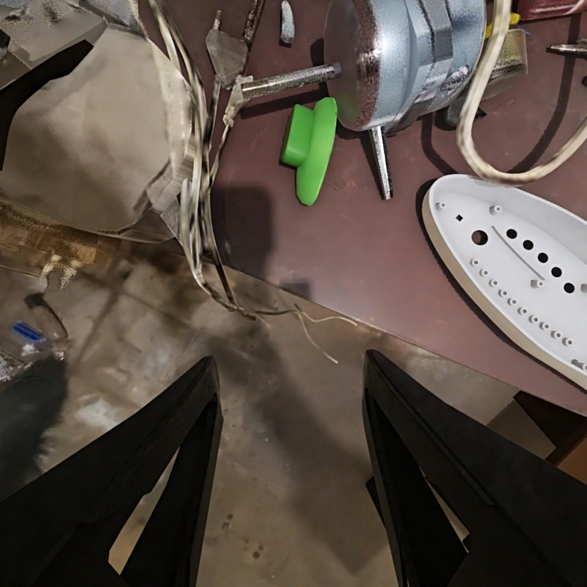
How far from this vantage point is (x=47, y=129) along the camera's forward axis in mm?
234

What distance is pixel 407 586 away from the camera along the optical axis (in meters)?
0.069

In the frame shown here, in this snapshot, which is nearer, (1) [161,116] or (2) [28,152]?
(1) [161,116]

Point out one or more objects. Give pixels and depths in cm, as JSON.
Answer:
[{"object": "long white cable", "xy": [490, 61], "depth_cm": 17.4}, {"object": "cord", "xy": [213, 294], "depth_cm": 24.1}, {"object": "white plastic housing", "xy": [539, 319], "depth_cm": 21.9}]

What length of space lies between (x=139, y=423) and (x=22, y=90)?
339mm

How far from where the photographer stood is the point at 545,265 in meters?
0.226

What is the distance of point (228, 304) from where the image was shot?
0.253 m

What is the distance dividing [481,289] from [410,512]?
0.173m

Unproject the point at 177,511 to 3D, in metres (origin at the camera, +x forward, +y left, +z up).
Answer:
(0.075, 0.029, -0.055)

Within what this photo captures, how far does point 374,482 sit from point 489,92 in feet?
2.349

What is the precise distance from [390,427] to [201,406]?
5.4 cm

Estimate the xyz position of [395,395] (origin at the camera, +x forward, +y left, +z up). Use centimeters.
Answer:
(6.9, -2.4, -2.4)

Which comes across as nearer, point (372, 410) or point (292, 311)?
point (372, 410)

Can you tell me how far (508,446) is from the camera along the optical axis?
50mm

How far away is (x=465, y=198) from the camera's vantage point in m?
0.236

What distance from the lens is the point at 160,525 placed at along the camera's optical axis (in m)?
0.074

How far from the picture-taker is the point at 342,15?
0.170 metres

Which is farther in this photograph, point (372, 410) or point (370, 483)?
point (370, 483)
